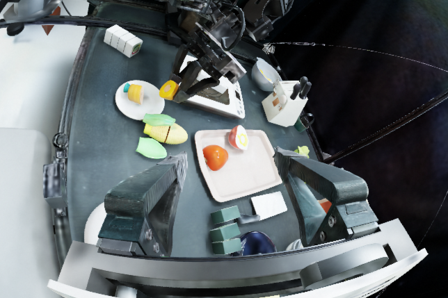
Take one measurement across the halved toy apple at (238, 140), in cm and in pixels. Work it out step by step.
Physical size ≈ 5.0 cm
Endpoints: (234, 127), (241, 149)
Apparent size = √((241 - 234)² + (149 - 127)²) = 23 px
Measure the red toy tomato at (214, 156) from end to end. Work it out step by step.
Physical size ≈ 5.1 cm
Endpoints: (205, 146), (223, 165)
Apparent size = √((223 - 205)² + (165 - 146)²) = 26 px
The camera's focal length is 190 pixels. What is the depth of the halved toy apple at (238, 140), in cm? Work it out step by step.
Depth = focal length × physical size / apparent size = 190 × 5.0 / 23 = 41.3 cm
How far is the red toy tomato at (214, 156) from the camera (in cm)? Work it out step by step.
Depth = focal length × physical size / apparent size = 190 × 5.1 / 26 = 37.3 cm
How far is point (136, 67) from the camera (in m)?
0.370
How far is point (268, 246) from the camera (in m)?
0.358
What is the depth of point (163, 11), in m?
0.516
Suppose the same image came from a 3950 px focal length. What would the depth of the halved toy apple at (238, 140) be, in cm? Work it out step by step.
Depth = focal length × physical size / apparent size = 3950 × 5.0 / 23 = 858.7 cm
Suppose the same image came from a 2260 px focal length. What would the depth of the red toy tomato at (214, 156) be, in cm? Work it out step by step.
Depth = focal length × physical size / apparent size = 2260 × 5.1 / 26 = 443.3 cm
